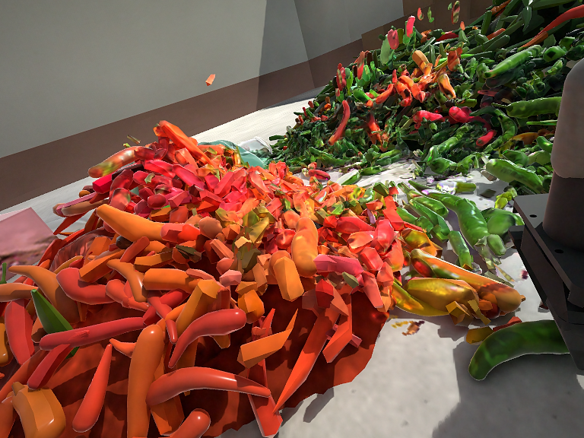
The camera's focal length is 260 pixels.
Operator: How far off is the loose orange-red pepper at pixel (112,166) from whoever took this picture?
Robot: 13.8 inches.
Operator: How far are point (158,148) and point (200,433) from each other?
Robot: 14.2 inches.
Operator: Tell me the distance between the camera and point (158,148).
Robot: 15.5 inches.
Operator: camera to point (268,403) distance pls
Robot: 8.5 inches.
